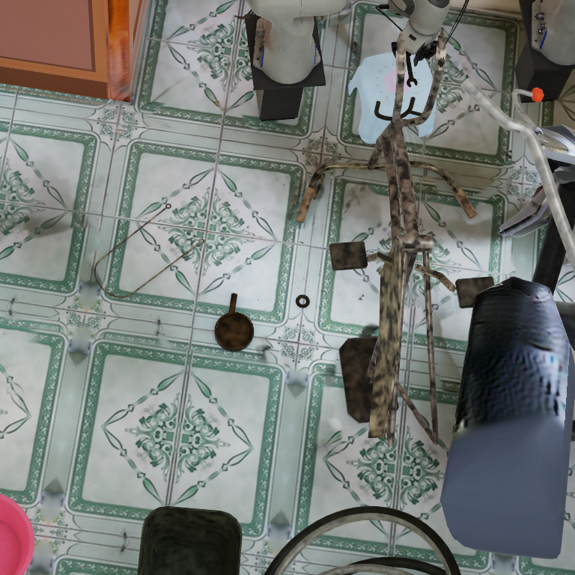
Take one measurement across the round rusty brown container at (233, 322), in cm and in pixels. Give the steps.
Physical size ≈ 10.3 cm
Edge pixels: (221, 316), (253, 333)
Apparent size = sqrt((253 - 221)^2 + (333 - 316)^2) = 36 px
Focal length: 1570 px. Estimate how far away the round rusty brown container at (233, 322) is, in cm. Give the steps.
Distance from the camera = focal length * physical size / apparent size = 1570 * 10.3 / 36 = 449.2 cm
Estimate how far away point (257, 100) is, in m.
4.611
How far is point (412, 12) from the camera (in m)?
4.139
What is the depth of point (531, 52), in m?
4.426
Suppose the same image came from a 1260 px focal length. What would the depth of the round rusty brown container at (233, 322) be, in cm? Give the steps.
Distance from the camera = focal length * physical size / apparent size = 1260 * 10.3 / 36 = 360.5 cm
